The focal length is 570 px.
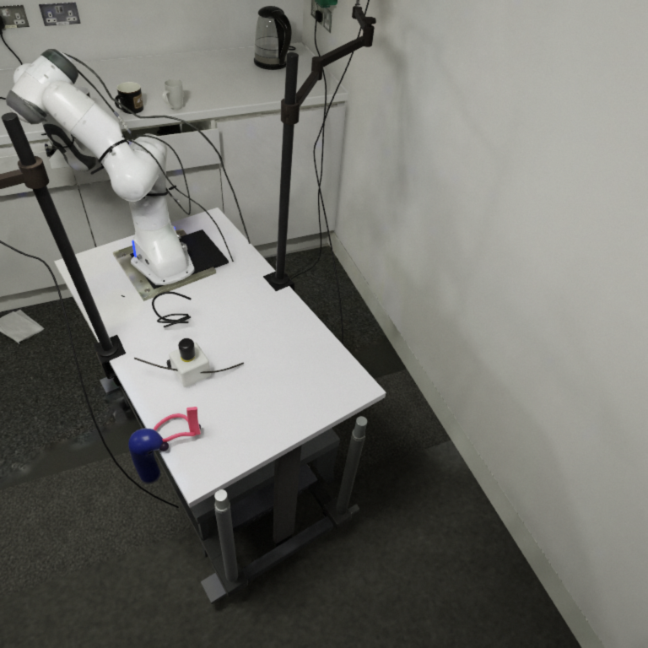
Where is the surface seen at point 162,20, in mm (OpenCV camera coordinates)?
(-730, -1371, 2555)

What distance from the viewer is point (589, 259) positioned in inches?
57.14

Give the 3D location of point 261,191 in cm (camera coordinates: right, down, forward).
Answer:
(-30.1, -63.7, 271.0)

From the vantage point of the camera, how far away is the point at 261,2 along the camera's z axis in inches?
104.81

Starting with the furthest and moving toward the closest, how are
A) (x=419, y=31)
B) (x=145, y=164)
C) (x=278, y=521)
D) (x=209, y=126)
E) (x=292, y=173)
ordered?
(x=292, y=173) → (x=209, y=126) → (x=419, y=31) → (x=278, y=521) → (x=145, y=164)

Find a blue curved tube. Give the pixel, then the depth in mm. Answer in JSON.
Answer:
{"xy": [139, 444], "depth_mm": 1376}

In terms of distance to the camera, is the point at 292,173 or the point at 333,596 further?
the point at 292,173

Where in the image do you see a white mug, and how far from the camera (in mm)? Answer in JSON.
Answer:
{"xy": [176, 97], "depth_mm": 2260}

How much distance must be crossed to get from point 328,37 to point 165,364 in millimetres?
1777

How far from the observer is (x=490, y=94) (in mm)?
1650

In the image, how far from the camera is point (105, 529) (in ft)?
6.640

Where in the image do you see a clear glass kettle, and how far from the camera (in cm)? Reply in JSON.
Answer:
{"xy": [279, 30], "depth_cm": 251.7}

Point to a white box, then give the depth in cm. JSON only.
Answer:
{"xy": [191, 352], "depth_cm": 149.7}

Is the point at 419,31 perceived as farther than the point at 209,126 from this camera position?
No

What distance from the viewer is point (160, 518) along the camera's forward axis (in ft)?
6.773

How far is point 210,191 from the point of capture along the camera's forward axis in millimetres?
2608

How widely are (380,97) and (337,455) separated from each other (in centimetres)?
144.6

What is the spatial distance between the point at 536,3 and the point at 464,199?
2.028ft

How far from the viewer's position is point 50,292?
8.928ft

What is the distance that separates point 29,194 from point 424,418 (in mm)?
1882

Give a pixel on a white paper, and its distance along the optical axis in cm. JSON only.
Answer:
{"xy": [19, 321], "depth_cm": 265.2}

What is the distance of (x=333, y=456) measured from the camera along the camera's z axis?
2.044 meters
